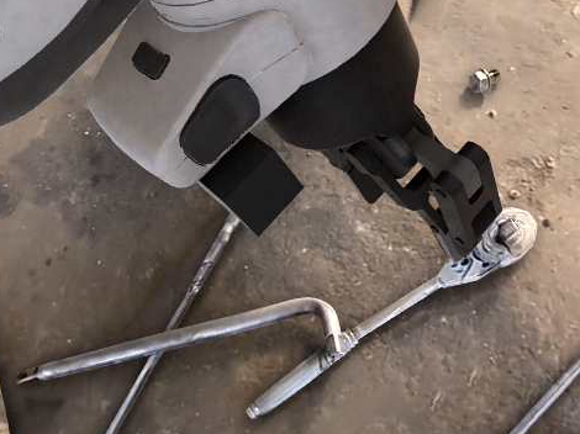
What depth would a depth sensor at the camera report for point (510, 73)?
56.1 cm

Depth to the silver ratchet wrench at pixel (518, 238), please.
47.8 cm

Estimate the camera's range to the long thin metal rod at pixel (152, 363).
50.3 cm

Could you check if point (431, 259) is closer to the camera than 100 cm?
yes

From the camera's point of view, is point (74, 100) or point (307, 352) farther away?
point (74, 100)

Where along the depth axis is point (480, 116), counting from the camera?
54.9 cm

